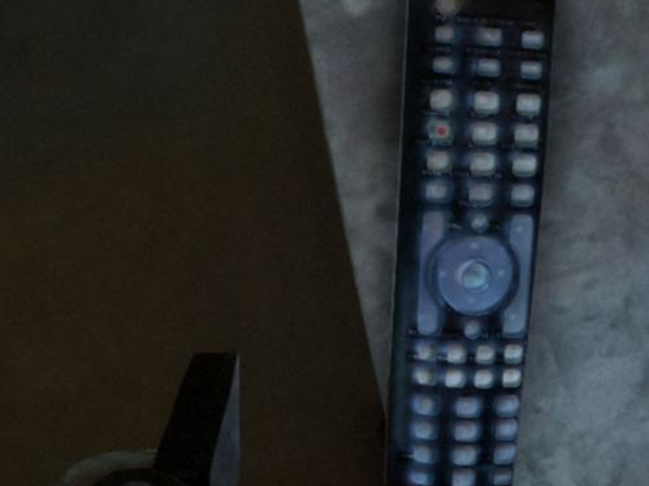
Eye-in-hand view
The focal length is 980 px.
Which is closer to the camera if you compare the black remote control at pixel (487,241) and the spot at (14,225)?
The black remote control at pixel (487,241)
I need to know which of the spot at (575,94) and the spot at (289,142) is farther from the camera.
The spot at (289,142)
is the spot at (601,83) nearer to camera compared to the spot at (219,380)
No
